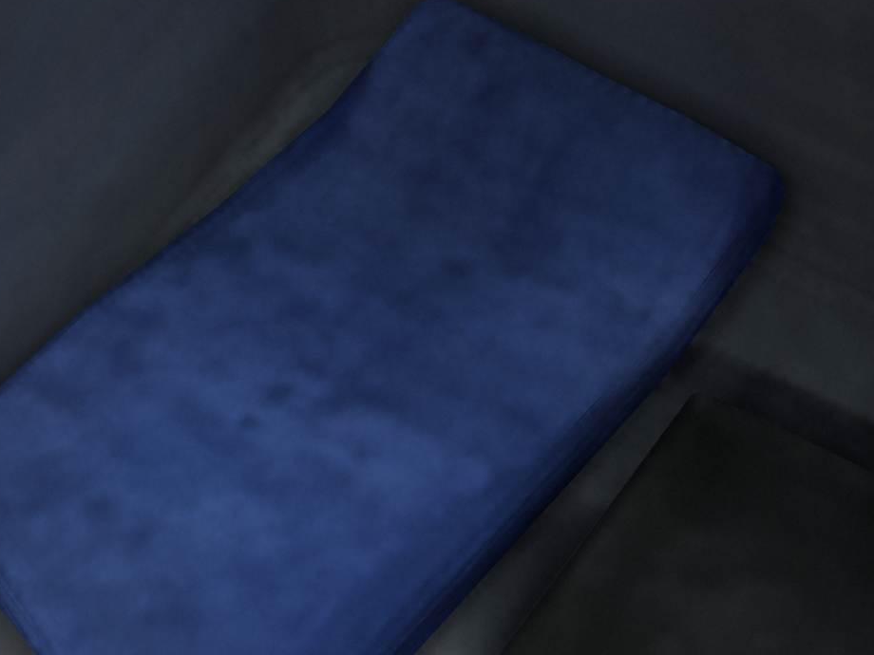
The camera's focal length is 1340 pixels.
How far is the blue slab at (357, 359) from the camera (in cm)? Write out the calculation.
True size ≈ 5.9 cm
Opposite edges: (216, 207), (520, 536)
Size in pixels = √((520 − 216)² + (536 − 207)²) = 448 px
Depth = focal length × true size / size in pixels = 1340 × 5.9 / 448 = 17.6 cm
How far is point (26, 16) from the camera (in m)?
0.142
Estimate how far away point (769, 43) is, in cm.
18.2
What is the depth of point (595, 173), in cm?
18.3
